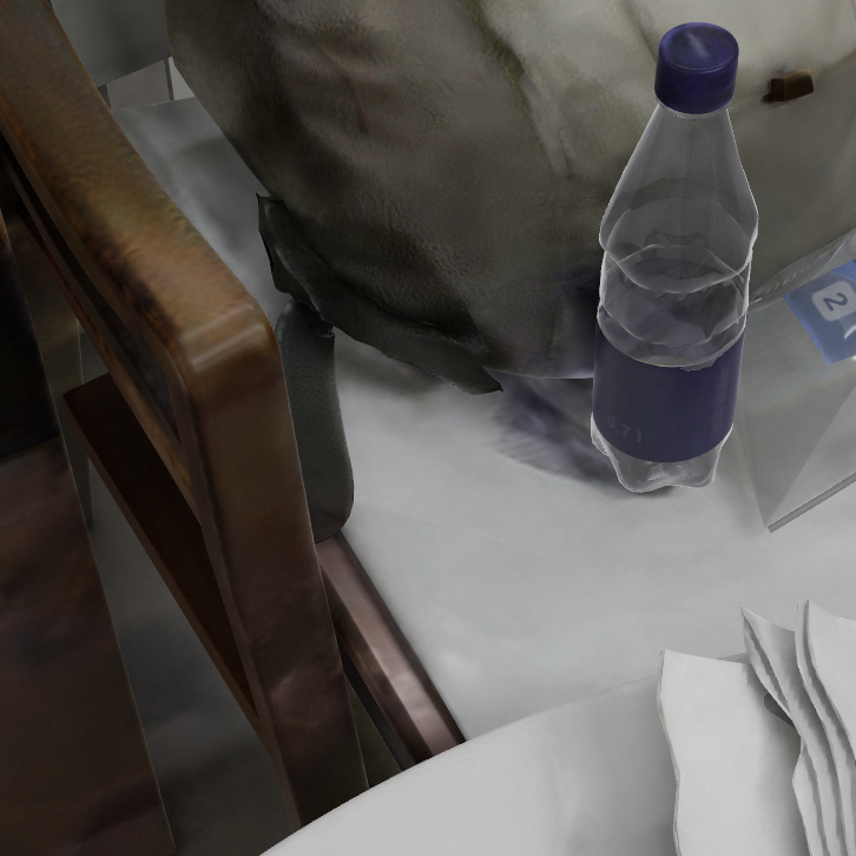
the plastic bottle at pixel <675, 224> depth estimate: 33.1 inches
width (the plastic bottle at pixel <675, 224>): 2.4 inches
